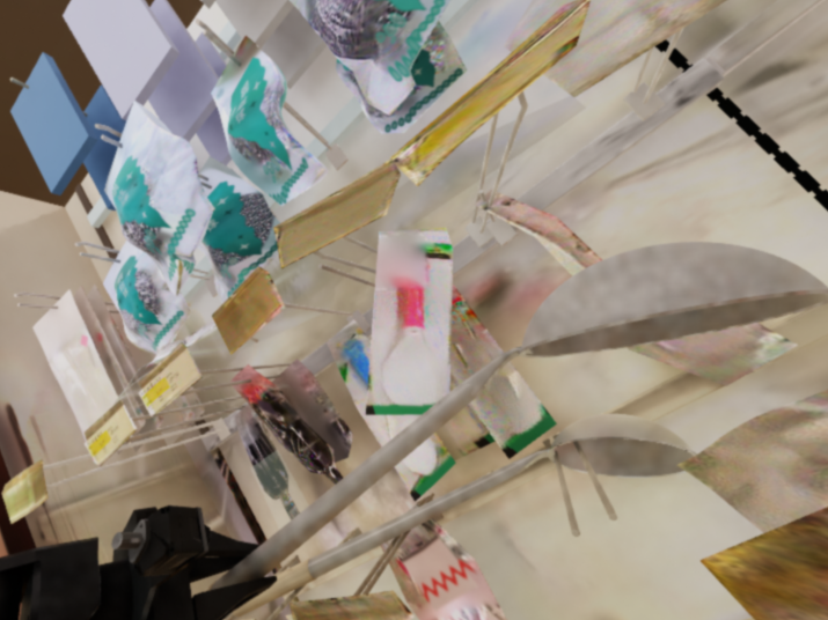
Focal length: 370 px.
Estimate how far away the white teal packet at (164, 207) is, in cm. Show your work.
Actual span ≈ 17.6 cm
Edges: (127, 118), (192, 273)
Apparent span = √((192 - 127)² + (273 - 118)²) = 168 px
Distance = focal length × actual span / apparent span = 370 × 17.6 / 168 = 38.8 cm
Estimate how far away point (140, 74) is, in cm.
46.2
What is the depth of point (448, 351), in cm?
38.7
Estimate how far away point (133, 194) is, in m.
0.38
